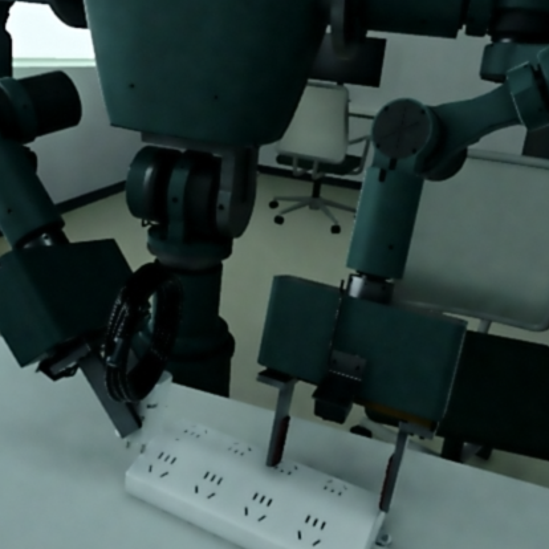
| which nearer the point at (532, 21) vs the white power strip at (281, 517) | white power strip at (281, 517) |
| the point at (310, 49) / the white power strip at (281, 517) distance (centimetres) | 52.3 |
| the point at (130, 515) depth value (centimetres) | 51.2 |
| farthest of the point at (439, 512) and the point at (226, 24) | point at (226, 24) |
| the point at (310, 49) depth estimate (centimetres) | 72.8 |
| the point at (284, 39) depth from viewpoint (centimetres) | 68.4 |
| the point at (306, 353) camera depth (centimetres) | 48.8 |
| range the point at (306, 353) to the point at (439, 512) (centimetres) | 20.0 |
